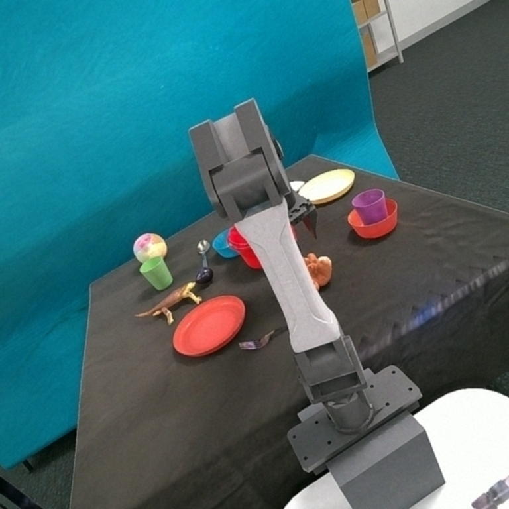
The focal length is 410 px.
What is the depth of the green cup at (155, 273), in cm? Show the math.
Actual size ≈ 10.3 cm
Edge pixels: (148, 259), (163, 289)
Size in the image = sqrt((163 - 148)^2 + (289 - 259)^2) = 34 px
Depth = focal length * actual size / size in the image = 410 * 10.3 / 34 = 124.2 cm
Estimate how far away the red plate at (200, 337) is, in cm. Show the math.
Actual size ≈ 18.5 cm
Edge pixels: (175, 349), (243, 303)
Size in the image = sqrt((243 - 175)^2 + (349 - 303)^2) = 82 px
Depth = focal length * actual size / size in the image = 410 * 18.5 / 82 = 92.5 cm
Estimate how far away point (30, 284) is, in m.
1.45
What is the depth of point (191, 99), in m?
1.37
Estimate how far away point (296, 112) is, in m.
1.53
